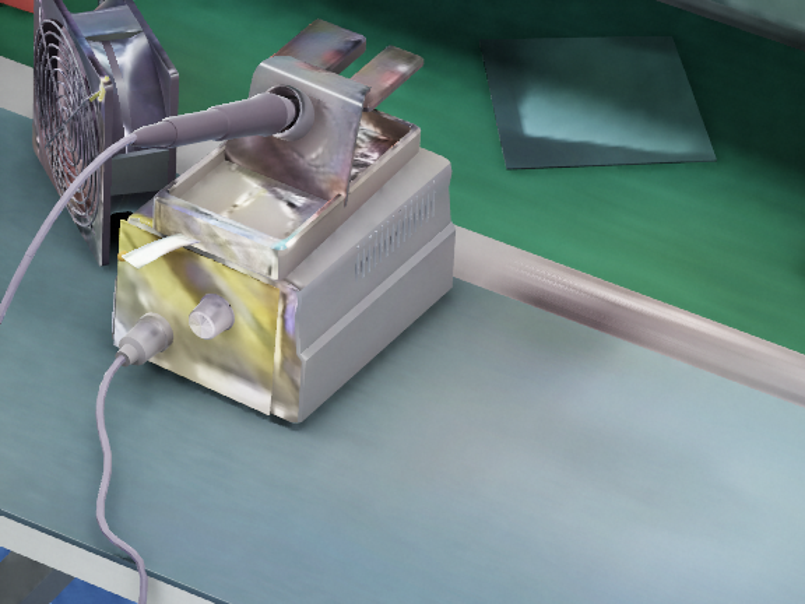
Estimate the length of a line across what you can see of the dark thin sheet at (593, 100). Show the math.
Physical size ≈ 12.0 cm
Edge pixels: (493, 104), (694, 97)
Size in pixels = √((694 − 493)² + (104 − 97)²) = 201 px
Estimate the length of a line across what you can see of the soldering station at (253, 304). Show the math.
Physical size ≈ 18.8 cm
Edge pixels: (111, 331), (452, 267)
Size in pixels = √((452 − 111)² + (331 − 267)²) = 347 px
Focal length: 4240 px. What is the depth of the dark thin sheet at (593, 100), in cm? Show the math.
Depth = focal length × physical size ÷ size in pixels = 4240 × 12.0 ÷ 201 = 253.1 cm
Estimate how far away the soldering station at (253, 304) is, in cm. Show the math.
Depth = focal length × physical size ÷ size in pixels = 4240 × 18.8 ÷ 347 = 229.7 cm
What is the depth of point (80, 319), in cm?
226.5
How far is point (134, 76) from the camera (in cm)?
226.7
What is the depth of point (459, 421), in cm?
222.0
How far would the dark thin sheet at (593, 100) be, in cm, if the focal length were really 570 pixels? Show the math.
Depth = focal length × physical size ÷ size in pixels = 570 × 12.0 ÷ 201 = 34.0 cm
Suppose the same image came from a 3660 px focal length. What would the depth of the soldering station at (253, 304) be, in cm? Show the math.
Depth = focal length × physical size ÷ size in pixels = 3660 × 18.8 ÷ 347 = 198.3 cm
